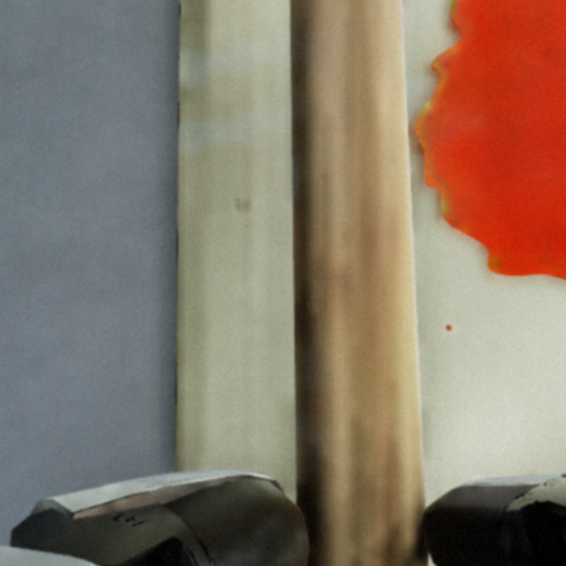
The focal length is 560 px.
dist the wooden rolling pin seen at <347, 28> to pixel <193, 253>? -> approximately 75 millimetres
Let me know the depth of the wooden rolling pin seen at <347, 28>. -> approximately 114 millimetres
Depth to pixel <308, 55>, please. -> approximately 117 millimetres
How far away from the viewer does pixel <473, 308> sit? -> approximately 153 millimetres
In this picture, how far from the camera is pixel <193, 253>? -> approximately 161 millimetres
